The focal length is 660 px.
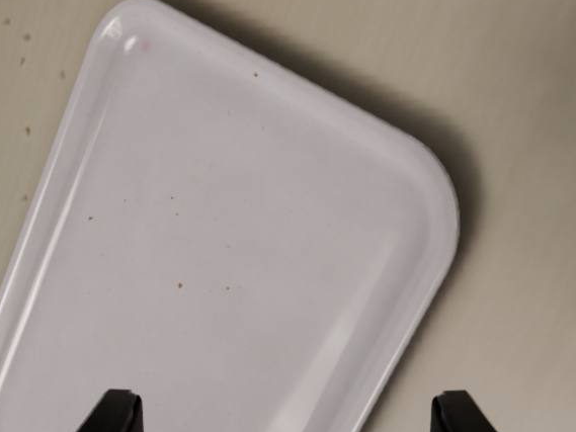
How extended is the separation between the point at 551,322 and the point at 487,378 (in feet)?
0.09

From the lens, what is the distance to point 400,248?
0.728ft

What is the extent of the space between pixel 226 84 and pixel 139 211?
7.1cm

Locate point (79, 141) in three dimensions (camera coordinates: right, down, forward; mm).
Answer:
(-99, -36, 312)

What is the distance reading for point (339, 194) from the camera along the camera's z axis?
0.23 m

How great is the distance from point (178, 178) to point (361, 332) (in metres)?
0.10

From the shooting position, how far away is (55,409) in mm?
324

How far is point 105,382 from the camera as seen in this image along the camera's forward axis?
303 mm

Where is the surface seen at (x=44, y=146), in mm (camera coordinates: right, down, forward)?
(-126, -36, 341)

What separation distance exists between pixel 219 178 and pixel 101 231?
75 mm

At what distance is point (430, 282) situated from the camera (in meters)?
0.20

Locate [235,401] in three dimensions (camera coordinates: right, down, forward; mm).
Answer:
(-20, 71, 260)

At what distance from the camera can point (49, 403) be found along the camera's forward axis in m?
0.33

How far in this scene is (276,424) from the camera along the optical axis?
249 millimetres

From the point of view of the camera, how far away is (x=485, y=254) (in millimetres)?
208

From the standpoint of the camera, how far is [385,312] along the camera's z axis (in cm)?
22.3

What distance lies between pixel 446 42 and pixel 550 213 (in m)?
0.06

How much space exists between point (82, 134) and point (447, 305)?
7.45 inches
